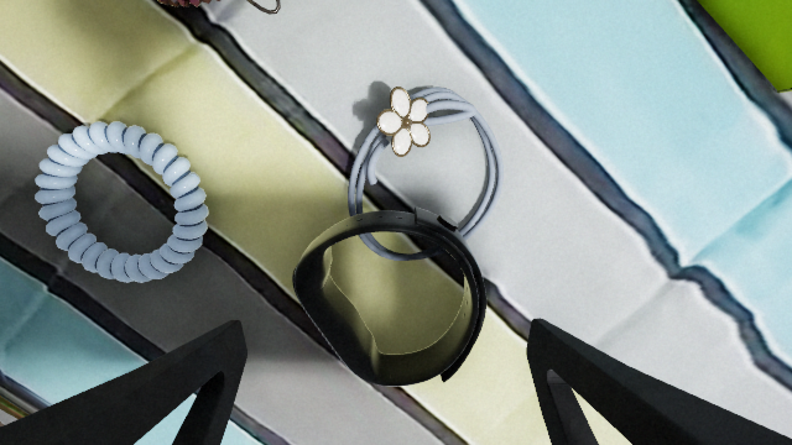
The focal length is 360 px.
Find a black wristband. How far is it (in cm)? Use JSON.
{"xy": [313, 286], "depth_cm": 10.9}
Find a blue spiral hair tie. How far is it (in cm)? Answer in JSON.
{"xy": [81, 141], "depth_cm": 10.9}
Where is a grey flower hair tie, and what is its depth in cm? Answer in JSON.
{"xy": [399, 119], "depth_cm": 10.3}
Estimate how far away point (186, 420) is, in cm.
9.1
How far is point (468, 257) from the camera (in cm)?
10.8
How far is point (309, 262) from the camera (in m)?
0.107
